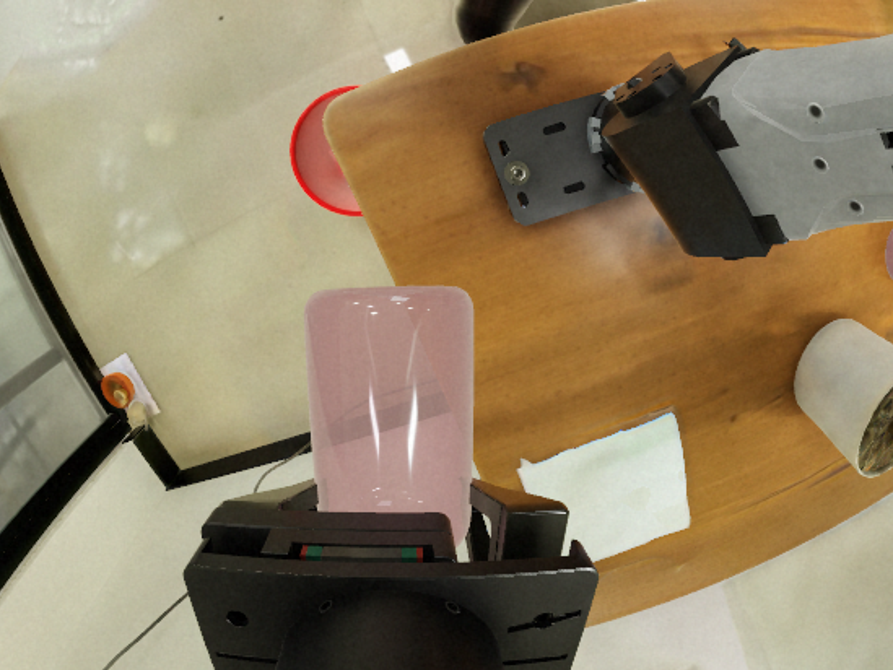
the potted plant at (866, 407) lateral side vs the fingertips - Right
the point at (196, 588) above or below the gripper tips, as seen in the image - Below
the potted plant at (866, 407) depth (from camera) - 224 millimeters
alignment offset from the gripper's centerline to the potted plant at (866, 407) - 352 millimeters to the right, 24 millimeters up
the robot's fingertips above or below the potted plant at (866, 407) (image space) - Below
